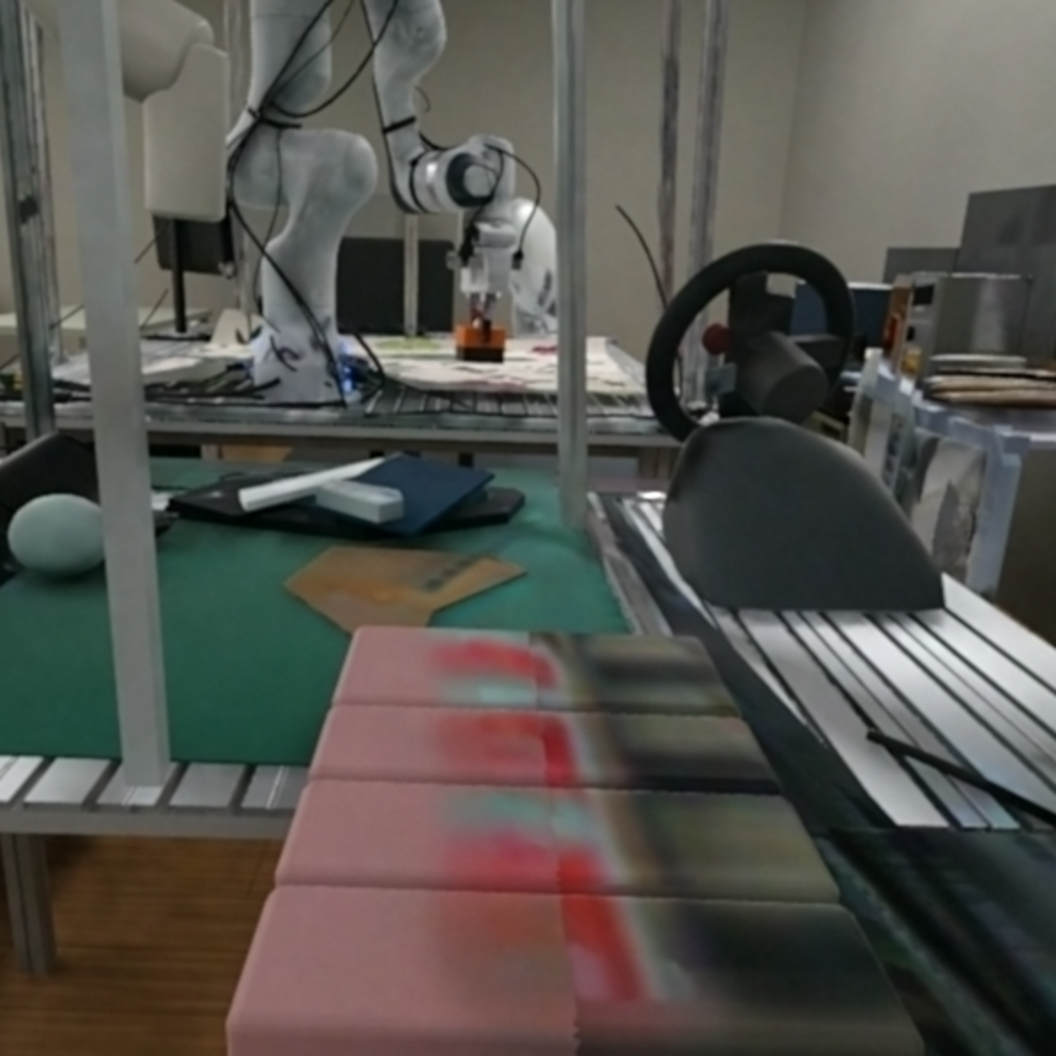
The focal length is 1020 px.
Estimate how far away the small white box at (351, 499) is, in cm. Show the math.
True size ≈ 9.6 cm
Edge pixels: (316, 493), (403, 509)
Apparent size = √((403 − 316)² + (509 − 493)²) = 88 px
Distance = focal length × true size ÷ apparent size = 1020 × 9.6 ÷ 88 = 111.3 cm
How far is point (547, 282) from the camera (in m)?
2.59
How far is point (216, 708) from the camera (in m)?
0.68
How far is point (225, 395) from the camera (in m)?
1.49
